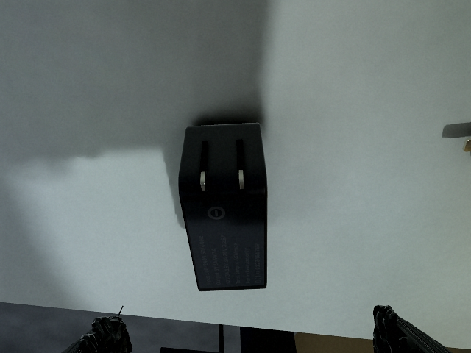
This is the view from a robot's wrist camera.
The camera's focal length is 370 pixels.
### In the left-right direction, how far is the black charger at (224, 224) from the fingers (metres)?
left: 0.007 m

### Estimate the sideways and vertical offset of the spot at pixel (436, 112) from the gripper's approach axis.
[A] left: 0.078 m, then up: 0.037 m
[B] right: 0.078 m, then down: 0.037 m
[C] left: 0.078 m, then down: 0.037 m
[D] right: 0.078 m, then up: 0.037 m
D

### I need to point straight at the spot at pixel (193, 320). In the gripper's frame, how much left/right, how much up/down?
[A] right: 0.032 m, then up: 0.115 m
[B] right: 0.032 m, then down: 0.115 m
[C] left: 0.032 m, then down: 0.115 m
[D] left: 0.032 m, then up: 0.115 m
C

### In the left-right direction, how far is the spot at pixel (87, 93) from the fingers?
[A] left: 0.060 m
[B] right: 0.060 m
A

